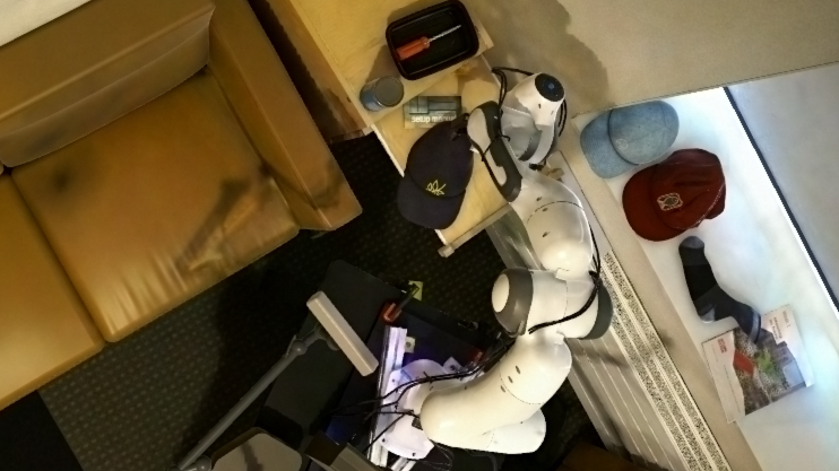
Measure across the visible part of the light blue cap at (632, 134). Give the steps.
Real size ≈ 24.4 cm
Edges: (584, 156), (678, 114)
Apparent size = sqrt((678 - 584)^2 + (156 - 114)^2) = 103 px
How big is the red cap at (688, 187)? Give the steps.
Real size ≈ 25.4 cm
Edges: (627, 221), (722, 169)
Apparent size = sqrt((722 - 627)^2 + (221 - 169)^2) = 108 px
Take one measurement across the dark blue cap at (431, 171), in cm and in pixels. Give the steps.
Real size ≈ 16.3 cm
Edges: (405, 163), (467, 183)
Apparent size = sqrt((467 - 405)^2 + (183 - 163)^2) = 65 px
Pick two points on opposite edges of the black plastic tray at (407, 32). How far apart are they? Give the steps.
Real size ≈ 15.4 cm
Edges: (420, 10), (444, 69)
Apparent size = sqrt((444 - 420)^2 + (69 - 10)^2) = 64 px
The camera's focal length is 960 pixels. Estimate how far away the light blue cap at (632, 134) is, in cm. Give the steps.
Depth = focal length * real size / apparent size = 960 * 24.4 / 103 = 227.4 cm
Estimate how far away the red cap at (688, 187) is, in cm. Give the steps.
Depth = focal length * real size / apparent size = 960 * 25.4 / 108 = 225.8 cm
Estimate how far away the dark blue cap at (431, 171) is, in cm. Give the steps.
Depth = focal length * real size / apparent size = 960 * 16.3 / 65 = 240.7 cm
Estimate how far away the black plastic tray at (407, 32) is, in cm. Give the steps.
Depth = focal length * real size / apparent size = 960 * 15.4 / 64 = 231.0 cm
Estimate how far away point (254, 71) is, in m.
2.292
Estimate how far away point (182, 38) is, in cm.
219.4
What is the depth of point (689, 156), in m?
2.377
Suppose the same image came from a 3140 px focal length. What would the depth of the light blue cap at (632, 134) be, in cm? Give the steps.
Depth = focal length * real size / apparent size = 3140 * 24.4 / 103 = 743.8 cm
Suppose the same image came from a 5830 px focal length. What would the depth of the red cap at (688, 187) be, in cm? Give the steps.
Depth = focal length * real size / apparent size = 5830 * 25.4 / 108 = 1371.1 cm
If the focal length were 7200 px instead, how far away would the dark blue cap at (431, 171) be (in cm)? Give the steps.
Depth = focal length * real size / apparent size = 7200 * 16.3 / 65 = 1805.5 cm
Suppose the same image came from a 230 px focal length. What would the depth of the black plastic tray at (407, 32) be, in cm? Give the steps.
Depth = focal length * real size / apparent size = 230 * 15.4 / 64 = 55.3 cm
